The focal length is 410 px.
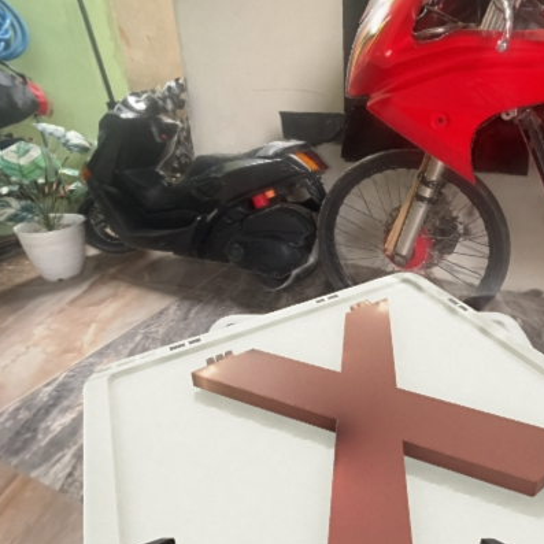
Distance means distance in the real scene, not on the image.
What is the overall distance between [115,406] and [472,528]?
0.700 ft

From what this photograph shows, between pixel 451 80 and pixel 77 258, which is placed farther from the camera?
pixel 77 258

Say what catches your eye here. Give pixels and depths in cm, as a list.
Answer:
- potted plant (48, 247): 171.5 cm
- black scooter (277, 206): 137.4 cm

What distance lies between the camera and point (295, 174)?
4.385ft

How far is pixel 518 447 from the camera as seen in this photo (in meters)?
0.193

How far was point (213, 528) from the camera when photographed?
20.9cm

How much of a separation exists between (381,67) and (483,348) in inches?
26.88

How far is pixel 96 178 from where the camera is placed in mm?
1749

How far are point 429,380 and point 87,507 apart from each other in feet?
0.636

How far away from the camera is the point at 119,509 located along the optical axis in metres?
0.225

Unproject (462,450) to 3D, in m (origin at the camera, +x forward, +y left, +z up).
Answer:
(0.198, -0.098, -0.089)

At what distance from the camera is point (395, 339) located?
0.304 m

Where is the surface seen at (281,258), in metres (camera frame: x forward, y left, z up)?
(1.352, -0.052, 0.052)

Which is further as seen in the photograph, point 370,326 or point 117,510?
point 370,326

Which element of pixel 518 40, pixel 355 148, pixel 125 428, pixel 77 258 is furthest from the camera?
pixel 77 258

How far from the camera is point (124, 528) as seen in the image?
0.715 ft

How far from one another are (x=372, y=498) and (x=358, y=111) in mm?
1042

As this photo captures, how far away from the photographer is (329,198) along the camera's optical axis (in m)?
1.190
